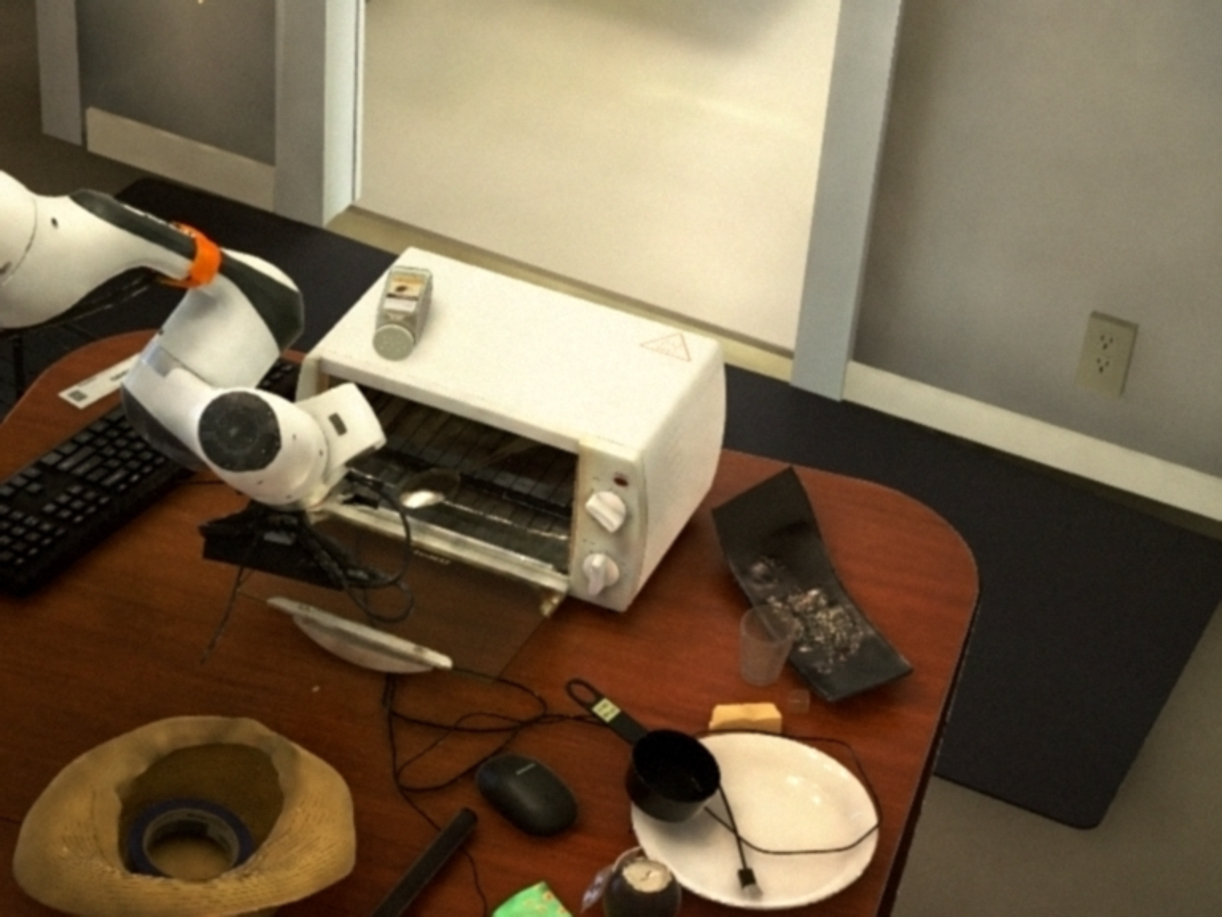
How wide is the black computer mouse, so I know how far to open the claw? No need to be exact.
6 cm.
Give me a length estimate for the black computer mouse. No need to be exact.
10 cm.
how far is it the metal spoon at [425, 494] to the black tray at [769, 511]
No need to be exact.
35 cm.
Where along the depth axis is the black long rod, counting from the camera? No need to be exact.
254 cm.
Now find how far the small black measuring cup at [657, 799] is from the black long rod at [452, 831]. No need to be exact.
18 cm.
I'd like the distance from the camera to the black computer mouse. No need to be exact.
257 cm.
